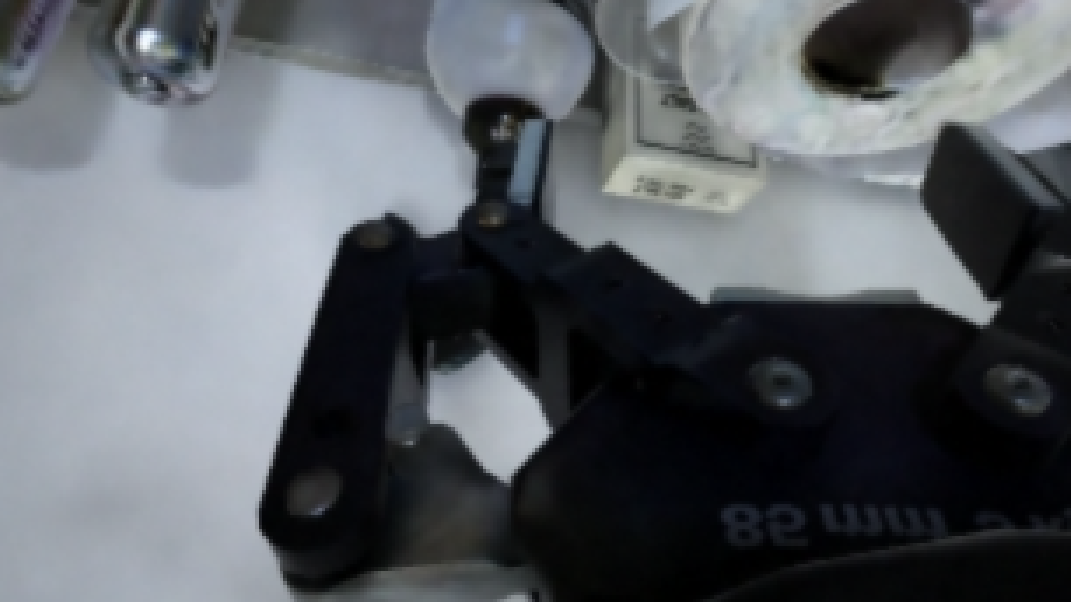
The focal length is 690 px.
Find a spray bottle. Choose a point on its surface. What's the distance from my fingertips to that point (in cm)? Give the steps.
Where the fingertips would meet: at (737, 126), depth ~ 16.8 cm
Spray bottle: at (477, 61), depth ~ 37.9 cm
Ahead = object depth - fingertip depth = 37.9 - 16.8 = 21.1 cm
Right of the fingertips ~ -9.6 cm
Down from the fingertips ~ -7.2 cm
Straight-line distance = sqrt(ahead**2 + right**2 + down**2) = sqrt(21.1**2 + (-9.6)**2 + (-7.2)**2) = 24.3 cm
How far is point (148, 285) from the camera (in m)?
0.383
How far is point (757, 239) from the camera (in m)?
0.522
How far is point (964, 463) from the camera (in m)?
0.078
